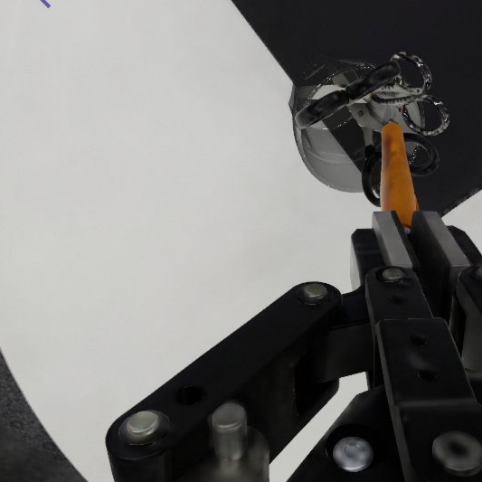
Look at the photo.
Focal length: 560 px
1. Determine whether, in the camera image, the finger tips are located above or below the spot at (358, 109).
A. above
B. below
B. below
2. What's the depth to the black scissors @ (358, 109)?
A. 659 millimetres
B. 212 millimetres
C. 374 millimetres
C. 374 millimetres
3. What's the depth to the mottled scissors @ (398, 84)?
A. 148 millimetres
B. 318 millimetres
B. 318 millimetres
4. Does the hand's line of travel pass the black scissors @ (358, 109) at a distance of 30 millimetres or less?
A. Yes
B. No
A. Yes
